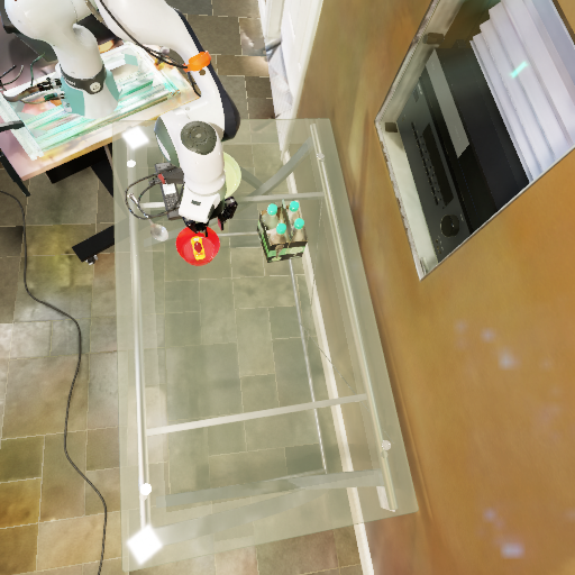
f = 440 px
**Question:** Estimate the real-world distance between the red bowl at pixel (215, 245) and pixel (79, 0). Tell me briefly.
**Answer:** ~2.2 feet

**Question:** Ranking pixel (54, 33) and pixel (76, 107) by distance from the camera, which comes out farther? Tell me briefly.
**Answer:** Pixel (76, 107) is more distant.

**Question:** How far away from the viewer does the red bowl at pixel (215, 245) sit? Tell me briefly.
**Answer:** 4.1 feet or so.

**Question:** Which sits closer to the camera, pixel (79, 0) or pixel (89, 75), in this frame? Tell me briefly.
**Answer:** Pixel (79, 0) is nearer the lens.

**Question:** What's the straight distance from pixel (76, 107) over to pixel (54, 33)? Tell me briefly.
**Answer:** Around 0.9 feet.

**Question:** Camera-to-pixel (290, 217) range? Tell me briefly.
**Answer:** Roughly 3.9 feet from the viewpoint.

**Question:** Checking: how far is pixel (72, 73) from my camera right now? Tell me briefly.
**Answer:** That's 3.9 feet.

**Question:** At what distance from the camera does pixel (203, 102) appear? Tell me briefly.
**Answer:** Approximately 3.0 feet.

